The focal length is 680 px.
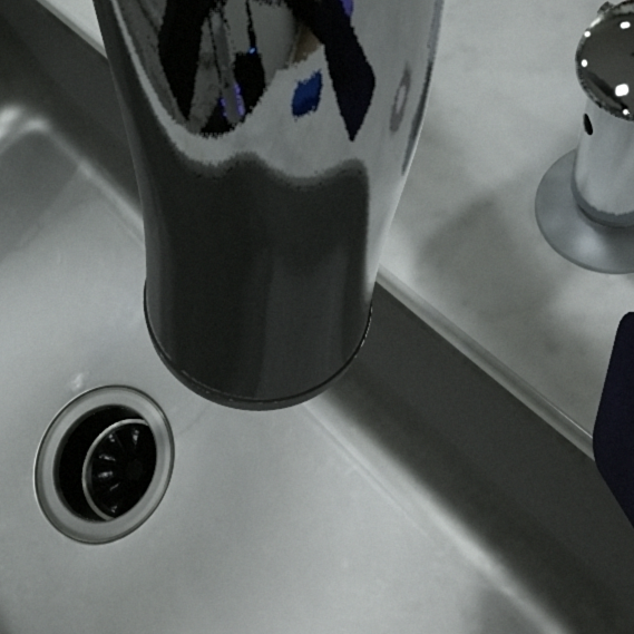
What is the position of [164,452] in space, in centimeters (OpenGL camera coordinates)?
(-11.6, -10.3, -51.6)

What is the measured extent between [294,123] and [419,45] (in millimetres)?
15

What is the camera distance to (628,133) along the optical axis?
0.576 ft

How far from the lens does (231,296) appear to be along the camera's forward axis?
95 mm

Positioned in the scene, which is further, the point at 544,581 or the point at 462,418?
the point at 544,581

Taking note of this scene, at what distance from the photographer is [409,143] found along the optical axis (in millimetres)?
79

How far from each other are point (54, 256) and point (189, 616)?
0.322 m

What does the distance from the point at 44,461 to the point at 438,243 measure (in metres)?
0.416

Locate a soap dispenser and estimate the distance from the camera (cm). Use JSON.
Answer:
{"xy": [625, 135], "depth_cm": 17.7}

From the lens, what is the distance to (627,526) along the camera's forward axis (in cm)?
25.3

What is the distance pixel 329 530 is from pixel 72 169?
0.397 metres

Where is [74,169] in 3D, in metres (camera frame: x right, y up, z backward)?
(-0.226, 0.137, -0.617)

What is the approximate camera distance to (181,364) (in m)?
0.124

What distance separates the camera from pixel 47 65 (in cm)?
56.2

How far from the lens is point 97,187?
1.977 feet

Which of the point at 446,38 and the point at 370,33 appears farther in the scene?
the point at 446,38

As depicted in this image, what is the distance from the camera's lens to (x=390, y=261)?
9.88 inches
